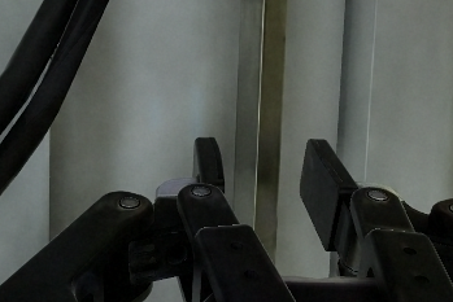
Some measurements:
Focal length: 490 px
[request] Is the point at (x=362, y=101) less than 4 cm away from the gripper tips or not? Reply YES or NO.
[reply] NO
